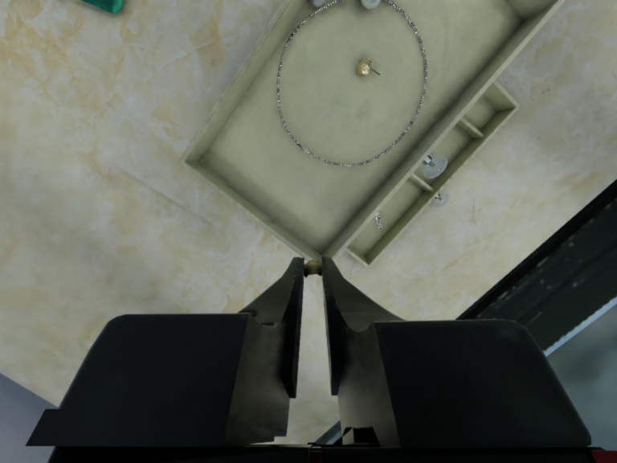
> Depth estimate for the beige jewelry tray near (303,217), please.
8.6 in
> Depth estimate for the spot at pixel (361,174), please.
8.2 in
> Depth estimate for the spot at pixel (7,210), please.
13.2 in
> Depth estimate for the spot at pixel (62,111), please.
11.9 in
